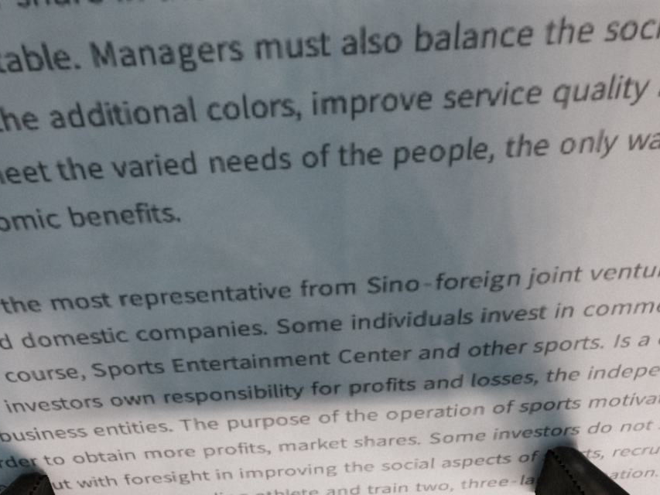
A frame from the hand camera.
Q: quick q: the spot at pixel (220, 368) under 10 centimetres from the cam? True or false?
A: True.
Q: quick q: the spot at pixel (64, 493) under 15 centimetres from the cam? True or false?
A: True.
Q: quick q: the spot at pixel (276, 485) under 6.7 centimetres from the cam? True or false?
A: False.
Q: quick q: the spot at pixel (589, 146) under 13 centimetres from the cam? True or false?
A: True.
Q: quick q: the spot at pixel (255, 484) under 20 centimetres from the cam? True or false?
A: True.
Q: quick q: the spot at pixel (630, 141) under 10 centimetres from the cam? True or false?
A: True.
